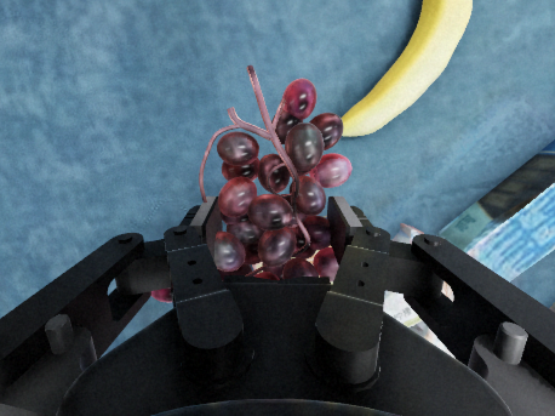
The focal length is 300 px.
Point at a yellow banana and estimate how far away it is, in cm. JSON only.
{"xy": [413, 79], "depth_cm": 25.6}
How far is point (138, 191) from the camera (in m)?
0.324
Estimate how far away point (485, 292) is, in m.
0.078
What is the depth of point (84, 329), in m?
0.078
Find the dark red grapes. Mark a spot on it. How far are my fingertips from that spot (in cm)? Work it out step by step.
Where the fingertips would meet: pixel (274, 216), depth ≈ 15.4 cm
Dark red grapes: pixel (275, 244), depth ≈ 13.4 cm
Forward = object depth − fingertip depth = 13.4 − 15.4 = -2.0 cm
Right of the fingertips ≈ 0.0 cm
Down from the fingertips ≈ 1.1 cm
Straight-line distance = √(forward² + right² + down²) = √((-2.0)² + 0.0² + 1.1²) = 2.3 cm
